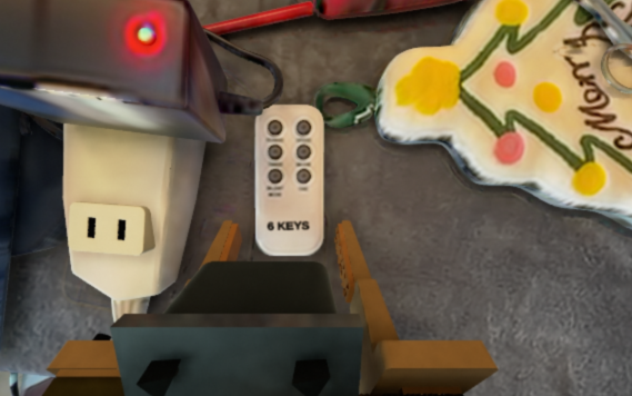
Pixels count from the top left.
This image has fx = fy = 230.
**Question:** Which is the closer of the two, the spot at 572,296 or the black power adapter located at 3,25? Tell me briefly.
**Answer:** The black power adapter located at 3,25 is closer to the camera.

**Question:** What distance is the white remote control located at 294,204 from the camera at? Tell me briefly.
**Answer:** Depth: 12.4 centimetres.

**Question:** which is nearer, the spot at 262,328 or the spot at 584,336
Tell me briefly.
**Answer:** The spot at 262,328, it seems.

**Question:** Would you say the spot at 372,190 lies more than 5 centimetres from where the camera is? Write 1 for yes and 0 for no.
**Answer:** 1

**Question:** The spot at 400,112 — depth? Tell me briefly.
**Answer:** About 12.0 centimetres.

